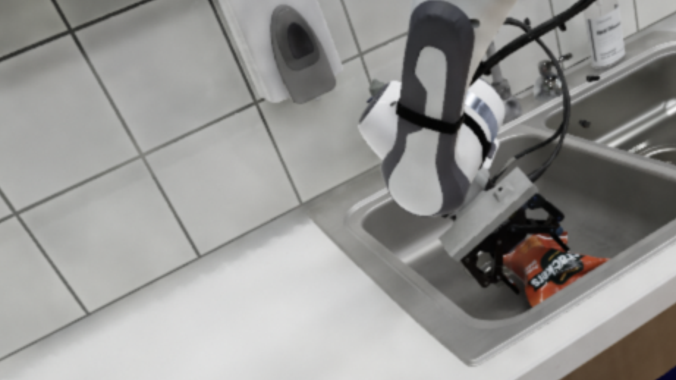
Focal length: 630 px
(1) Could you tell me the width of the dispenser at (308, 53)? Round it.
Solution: Maybe 8cm.
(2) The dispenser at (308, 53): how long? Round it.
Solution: 15cm or so.
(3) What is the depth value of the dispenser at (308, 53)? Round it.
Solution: Around 95cm.
